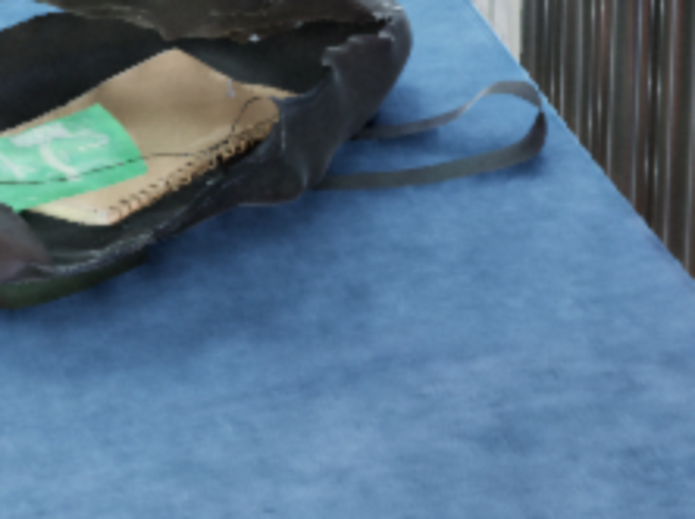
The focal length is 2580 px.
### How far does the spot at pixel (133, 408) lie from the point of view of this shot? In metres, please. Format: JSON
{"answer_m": 1.32}

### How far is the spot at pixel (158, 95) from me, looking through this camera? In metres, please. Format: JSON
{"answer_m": 1.60}

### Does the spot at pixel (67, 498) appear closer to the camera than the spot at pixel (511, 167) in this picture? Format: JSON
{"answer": true}

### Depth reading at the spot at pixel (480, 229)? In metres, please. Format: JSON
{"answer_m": 1.48}

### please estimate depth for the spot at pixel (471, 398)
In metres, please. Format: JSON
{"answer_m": 1.32}

